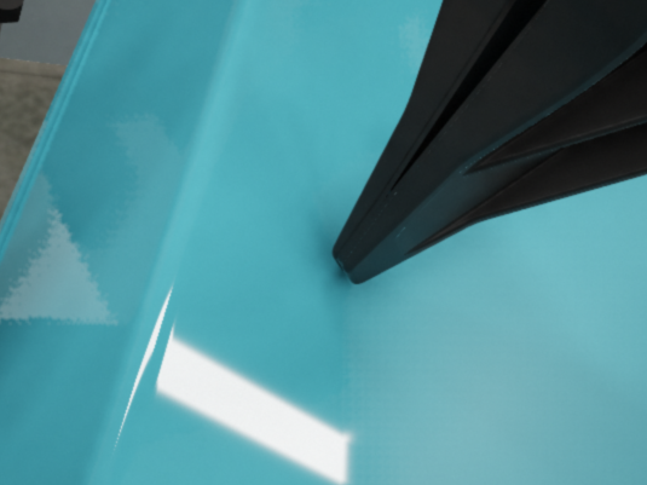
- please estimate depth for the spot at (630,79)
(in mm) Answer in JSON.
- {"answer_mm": 236}
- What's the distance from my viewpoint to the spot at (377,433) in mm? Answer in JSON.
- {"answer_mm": 249}
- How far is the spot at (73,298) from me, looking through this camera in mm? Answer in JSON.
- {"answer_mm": 260}
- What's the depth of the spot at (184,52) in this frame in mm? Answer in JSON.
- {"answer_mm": 293}
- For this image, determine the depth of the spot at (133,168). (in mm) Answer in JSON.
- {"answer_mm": 276}
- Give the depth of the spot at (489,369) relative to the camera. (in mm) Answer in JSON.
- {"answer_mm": 278}
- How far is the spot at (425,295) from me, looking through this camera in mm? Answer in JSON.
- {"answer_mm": 275}
